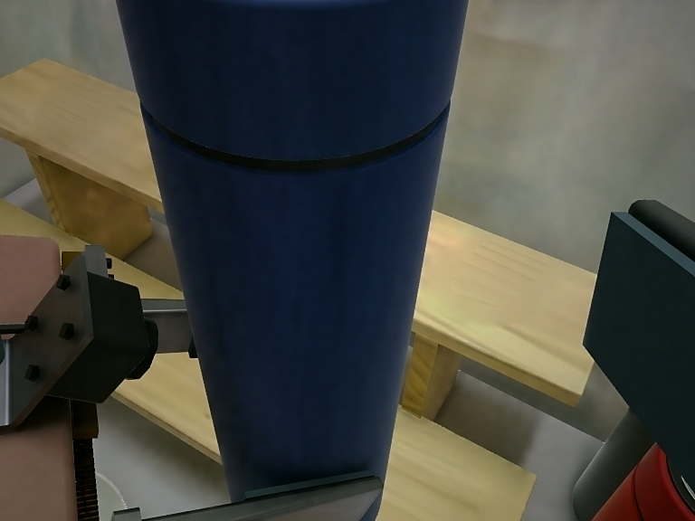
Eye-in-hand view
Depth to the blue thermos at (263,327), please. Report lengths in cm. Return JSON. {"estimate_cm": 13.6}
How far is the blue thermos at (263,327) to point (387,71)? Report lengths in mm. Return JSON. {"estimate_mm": 64}
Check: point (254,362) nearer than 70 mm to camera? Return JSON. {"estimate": false}
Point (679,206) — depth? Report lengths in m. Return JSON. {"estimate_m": 0.397}
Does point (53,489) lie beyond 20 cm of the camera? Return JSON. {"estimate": false}
